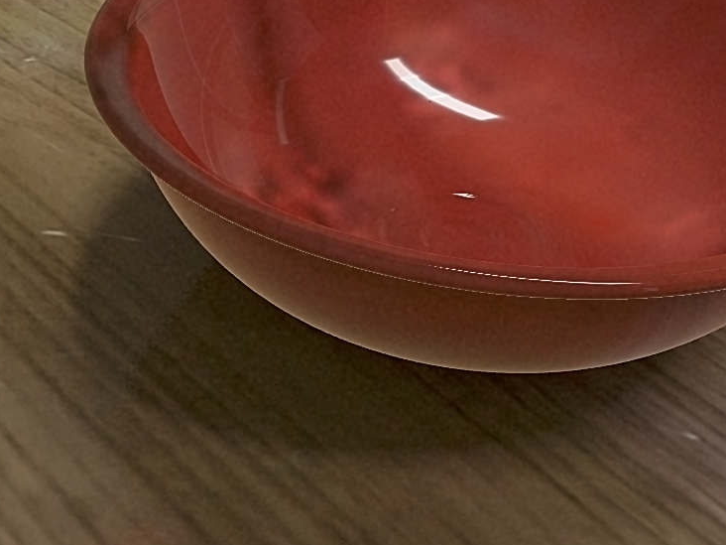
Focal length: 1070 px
- Is the spot at (353, 15) further back in the scene than the spot at (353, 275)? Write 1 for yes and 0 for no.
= 1
- The spot at (353, 275) is how far from the red bowl at pixel (285, 59)? Answer in meters. Just the number.
= 0.118
- How far off is the spot at (193, 393) from whoever took this picture? Answer in meters. Just the number.
= 0.211
- How far is the spot at (193, 393) away from the spot at (520, 340)? Answer in meters. Just the number.
= 0.070
- How far into the scene is the red bowl at pixel (285, 59), counting from the camera? Answer in meters. Just the number.
= 0.273
- The spot at (382, 100) and the spot at (204, 364): which is further from the camera?
= spot at (382, 100)
